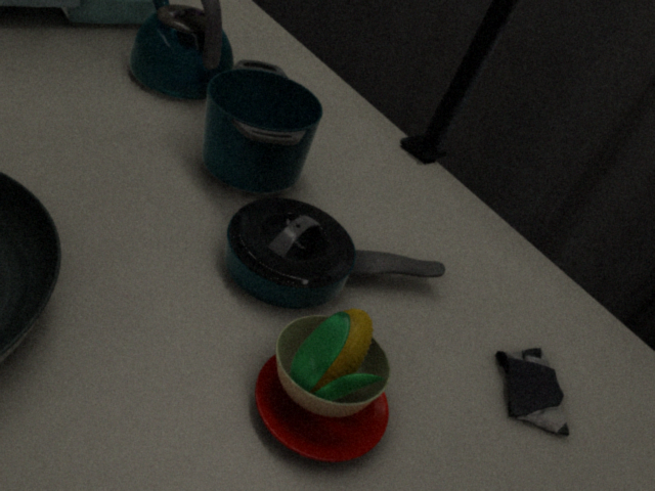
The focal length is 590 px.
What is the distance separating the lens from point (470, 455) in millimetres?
426

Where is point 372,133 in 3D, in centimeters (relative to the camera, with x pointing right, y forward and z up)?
(5.7, 74.3, 14.2)

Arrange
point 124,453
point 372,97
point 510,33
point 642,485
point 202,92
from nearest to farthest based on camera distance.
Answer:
point 124,453 < point 642,485 < point 202,92 < point 510,33 < point 372,97

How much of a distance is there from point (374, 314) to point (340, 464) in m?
0.147

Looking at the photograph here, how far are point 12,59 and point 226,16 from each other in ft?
1.126

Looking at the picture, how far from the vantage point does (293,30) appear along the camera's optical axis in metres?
1.687

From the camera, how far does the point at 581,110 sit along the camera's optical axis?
1.060 meters

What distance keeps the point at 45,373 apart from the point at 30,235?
119 mm

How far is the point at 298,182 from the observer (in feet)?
2.040

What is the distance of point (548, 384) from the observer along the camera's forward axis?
0.492m

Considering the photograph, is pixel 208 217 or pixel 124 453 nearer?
pixel 124 453

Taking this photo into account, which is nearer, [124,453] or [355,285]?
[124,453]

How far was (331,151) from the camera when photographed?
2.247 feet

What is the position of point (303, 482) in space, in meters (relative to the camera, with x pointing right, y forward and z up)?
(-0.016, 0.377, -0.153)

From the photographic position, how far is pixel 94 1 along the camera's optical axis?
0.729 m

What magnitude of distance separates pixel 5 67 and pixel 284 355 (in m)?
0.473

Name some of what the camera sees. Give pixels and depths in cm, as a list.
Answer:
- toy food (320,356): 38.8 cm
- teal pot (271,144): 54.2 cm
- teal frying pan (276,294): 47.0 cm

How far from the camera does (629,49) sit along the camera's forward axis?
0.969 metres
